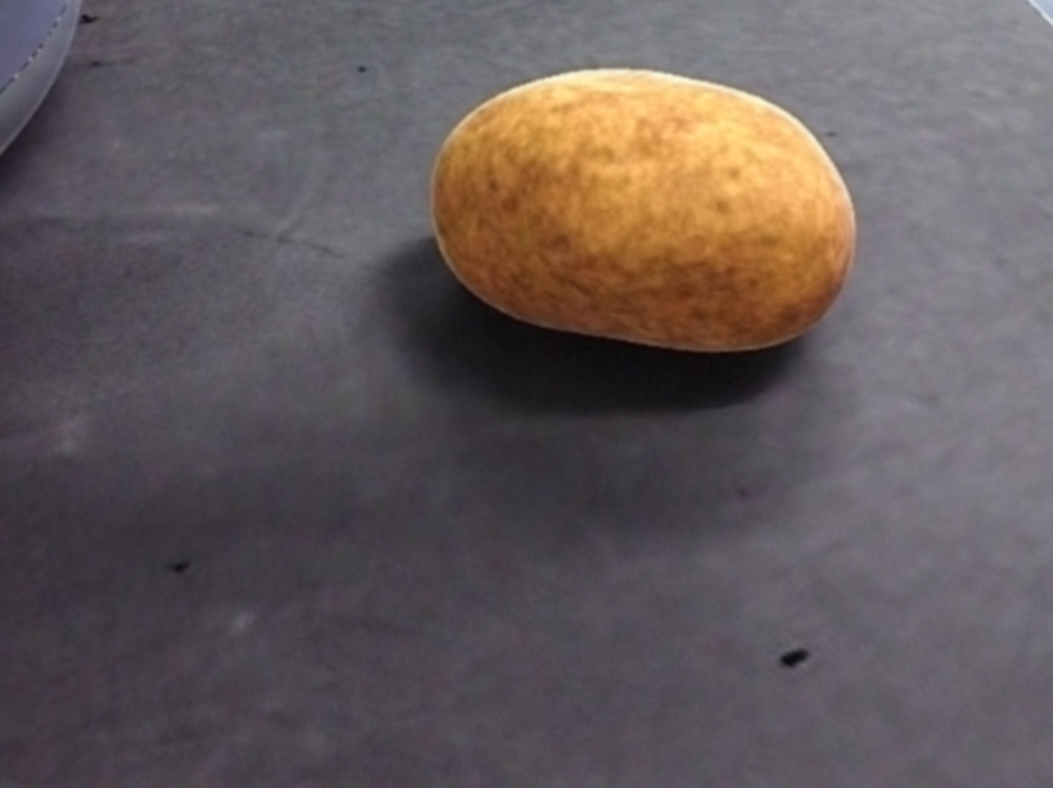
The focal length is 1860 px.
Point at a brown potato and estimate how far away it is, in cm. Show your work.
Position in the image: (600, 246)
Edge pixels: (433, 172), (854, 242)
Size in the image = sqrt((854 - 433)^2 + (242 - 172)^2) = 427 px
True size: about 9.3 cm
Depth = focal length * true size / size in the image = 1860 * 9.3 / 427 = 40.5 cm
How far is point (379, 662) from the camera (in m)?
0.342
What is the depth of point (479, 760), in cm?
32.5
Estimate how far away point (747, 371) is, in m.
0.404
